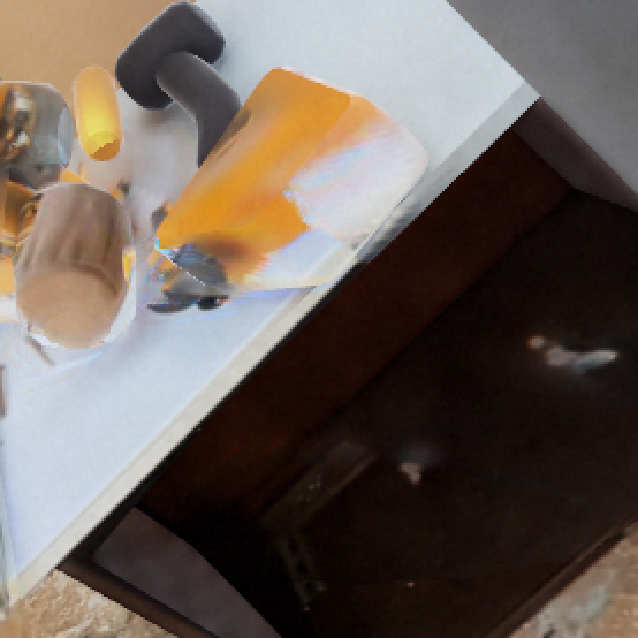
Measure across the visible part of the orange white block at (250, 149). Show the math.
Physical span ≈ 13.7 cm
Opposite edges: (184, 271), (295, 69)
Span in pixels = √((295 - 184)² + (271 - 69)²) = 230 px
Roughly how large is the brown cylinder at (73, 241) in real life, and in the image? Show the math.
Physical span ≈ 11.0 cm
Opposite edges: (73, 182), (73, 349)
Span in pixels = 349 - 182 = 167 px
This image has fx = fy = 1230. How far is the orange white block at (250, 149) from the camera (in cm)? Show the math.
Depth = focal length · physical span / span in pixels = 1230 · 13.7 / 230 = 73.3 cm
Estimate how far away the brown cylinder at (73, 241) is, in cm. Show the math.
Depth = focal length · physical span / span in pixels = 1230 · 11.0 / 167 = 81.0 cm
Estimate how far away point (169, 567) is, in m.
1.062
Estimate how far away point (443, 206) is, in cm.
118.0
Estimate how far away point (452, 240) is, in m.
1.211
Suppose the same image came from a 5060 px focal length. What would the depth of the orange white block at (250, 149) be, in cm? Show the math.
Depth = focal length · physical span / span in pixels = 5060 · 13.7 / 230 = 301.4 cm
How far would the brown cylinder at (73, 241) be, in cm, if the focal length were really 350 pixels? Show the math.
Depth = focal length · physical span / span in pixels = 350 · 11.0 / 167 = 23.1 cm
